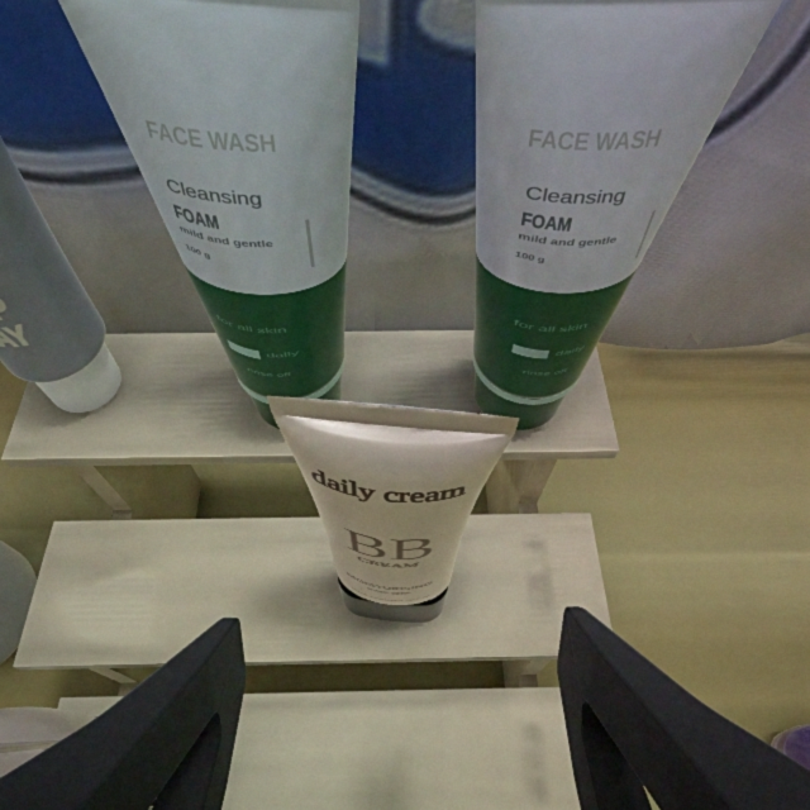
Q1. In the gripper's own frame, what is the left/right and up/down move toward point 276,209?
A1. Go 2.6 cm left and 6.5 cm up.

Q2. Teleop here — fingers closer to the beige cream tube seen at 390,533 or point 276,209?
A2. closer: the beige cream tube seen at 390,533

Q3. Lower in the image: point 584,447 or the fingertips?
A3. The fingertips are lower in the image.

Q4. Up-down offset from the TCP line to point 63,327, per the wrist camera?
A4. Go 3.1 cm up.

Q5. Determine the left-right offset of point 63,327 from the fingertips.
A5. Just about 9.3 cm left.

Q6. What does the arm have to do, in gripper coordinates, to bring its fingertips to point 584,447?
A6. You'd move 5.7 cm right, 1.2 cm down and 9.7 cm forward.

